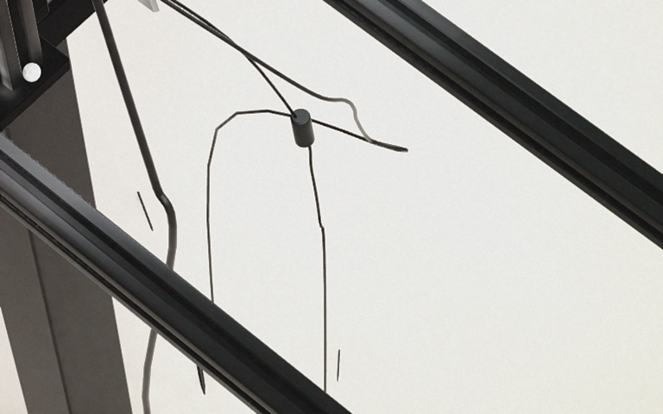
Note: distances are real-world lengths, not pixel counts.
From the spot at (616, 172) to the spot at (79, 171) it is 43.9 cm.
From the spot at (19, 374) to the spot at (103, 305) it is 11.4 cm.
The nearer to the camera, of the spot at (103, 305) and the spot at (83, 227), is the spot at (83, 227).
